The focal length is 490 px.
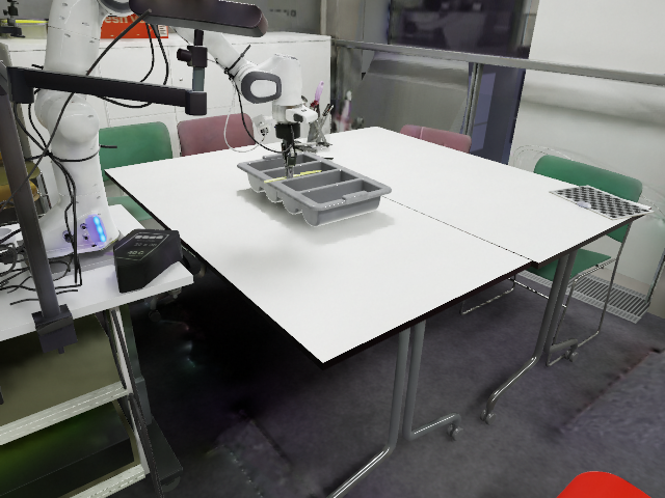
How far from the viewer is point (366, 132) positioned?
2.73 metres

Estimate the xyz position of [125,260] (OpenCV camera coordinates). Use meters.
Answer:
(-0.491, 0.028, 1.168)

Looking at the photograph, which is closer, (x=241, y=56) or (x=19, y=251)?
(x=19, y=251)

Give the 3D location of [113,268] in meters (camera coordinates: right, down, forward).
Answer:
(-0.566, 0.050, 1.277)

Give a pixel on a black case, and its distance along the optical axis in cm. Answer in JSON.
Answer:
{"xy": [134, 249], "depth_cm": 122.1}

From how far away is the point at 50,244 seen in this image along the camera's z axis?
1.26 metres

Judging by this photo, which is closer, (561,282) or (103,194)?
(103,194)

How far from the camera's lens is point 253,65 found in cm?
138.6

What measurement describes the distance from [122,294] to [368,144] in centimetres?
162.8

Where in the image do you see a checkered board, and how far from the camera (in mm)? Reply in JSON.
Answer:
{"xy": [604, 201], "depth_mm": 1843}

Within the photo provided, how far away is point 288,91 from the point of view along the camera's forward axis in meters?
1.38

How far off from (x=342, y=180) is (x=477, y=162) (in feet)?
2.64

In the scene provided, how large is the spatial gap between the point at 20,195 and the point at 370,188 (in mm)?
1044

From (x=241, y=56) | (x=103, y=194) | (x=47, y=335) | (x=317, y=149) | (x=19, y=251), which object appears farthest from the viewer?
(x=317, y=149)

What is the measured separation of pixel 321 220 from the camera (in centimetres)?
153.5

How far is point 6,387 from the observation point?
1291 mm

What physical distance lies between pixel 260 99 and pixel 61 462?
3.714 ft

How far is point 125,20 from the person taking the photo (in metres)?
2.68

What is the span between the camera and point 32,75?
2.257 ft
